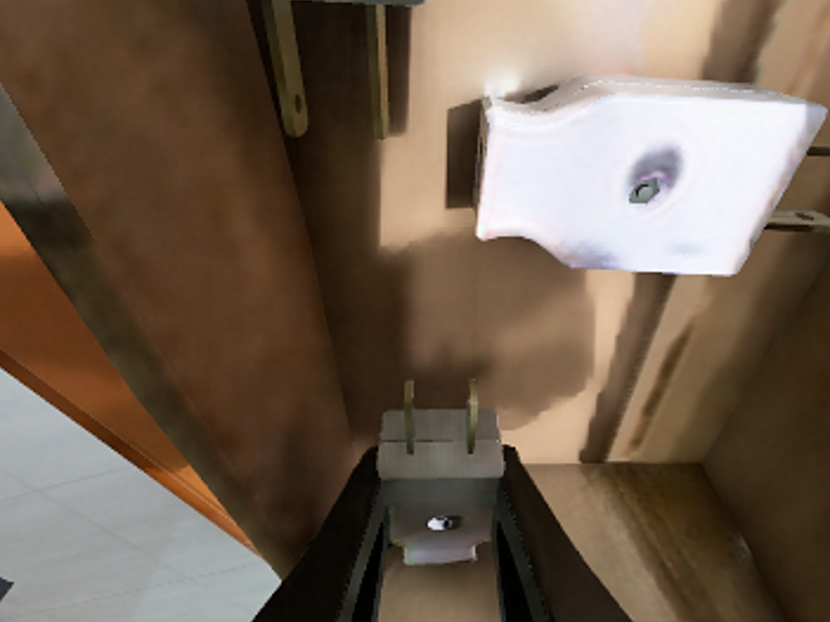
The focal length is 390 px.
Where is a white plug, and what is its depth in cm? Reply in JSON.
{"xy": [589, 79], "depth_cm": 5.8}
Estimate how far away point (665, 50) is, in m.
0.06
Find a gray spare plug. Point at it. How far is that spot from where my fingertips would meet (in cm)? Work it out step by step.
Where the fingertips would meet: at (440, 464), depth ≈ 9.3 cm
Gray spare plug: at (436, 426), depth ≈ 8.8 cm
Ahead = object depth − fingertip depth = 8.8 − 9.3 = -0.5 cm
Right of the fingertips ≈ -0.1 cm
Down from the fingertips ≈ -1.1 cm
Straight-line distance = √(ahead² + right² + down²) = √((-0.5)² + (-0.1)² + (-1.1)²) = 1.2 cm
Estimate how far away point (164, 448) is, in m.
0.15
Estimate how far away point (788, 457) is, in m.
0.09
